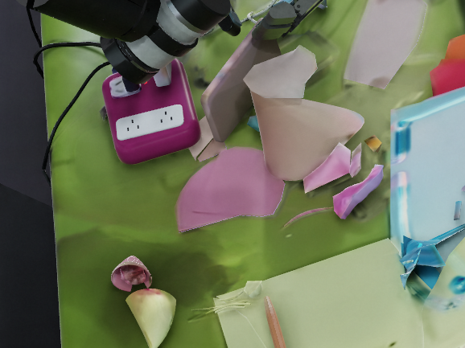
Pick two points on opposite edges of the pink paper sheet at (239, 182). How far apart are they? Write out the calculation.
Real span ≈ 11.1 cm
Edges: (179, 195), (274, 176)
Span in the image = √((274 − 179)² + (195 − 176)²) = 97 px
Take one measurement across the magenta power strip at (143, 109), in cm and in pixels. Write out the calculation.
Real span ≈ 10.2 cm
Edges: (108, 119), (192, 97)
Span in the image = √((192 − 108)² + (119 − 97)²) = 87 px
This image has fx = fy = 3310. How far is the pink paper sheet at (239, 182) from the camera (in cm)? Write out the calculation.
Distance from the camera = focal length × real span ÷ span in the image = 3310 × 11.1 ÷ 97 = 378.8 cm
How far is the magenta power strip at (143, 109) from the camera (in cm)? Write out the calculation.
Distance from the camera = focal length × real span ÷ span in the image = 3310 × 10.2 ÷ 87 = 388.1 cm
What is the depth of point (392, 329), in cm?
354.3
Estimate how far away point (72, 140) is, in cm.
389.4
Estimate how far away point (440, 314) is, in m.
3.53
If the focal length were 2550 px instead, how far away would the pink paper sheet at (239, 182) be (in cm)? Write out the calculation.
Distance from the camera = focal length × real span ÷ span in the image = 2550 × 11.1 ÷ 97 = 291.8 cm
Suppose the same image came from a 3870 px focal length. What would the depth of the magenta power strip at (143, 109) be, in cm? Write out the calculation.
Distance from the camera = focal length × real span ÷ span in the image = 3870 × 10.2 ÷ 87 = 453.7 cm
